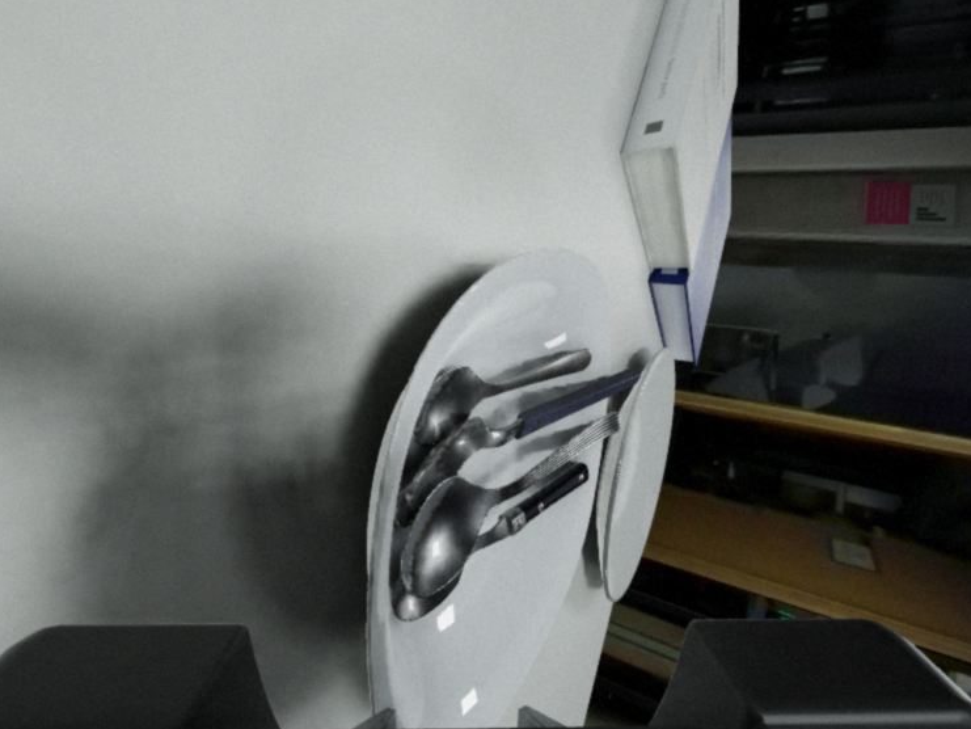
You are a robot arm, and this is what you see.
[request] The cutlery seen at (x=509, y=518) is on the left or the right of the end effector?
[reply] right
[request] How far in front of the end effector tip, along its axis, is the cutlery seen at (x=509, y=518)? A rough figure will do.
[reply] 0.11 metres
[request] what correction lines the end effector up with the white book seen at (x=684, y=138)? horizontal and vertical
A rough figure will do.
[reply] 0.17 metres to the right, then 0.18 metres up
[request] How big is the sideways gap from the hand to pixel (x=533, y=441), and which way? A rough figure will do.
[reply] 0.05 metres to the right
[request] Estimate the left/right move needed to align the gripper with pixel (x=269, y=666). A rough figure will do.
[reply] 0.06 metres to the left
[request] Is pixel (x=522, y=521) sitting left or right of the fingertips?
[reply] right
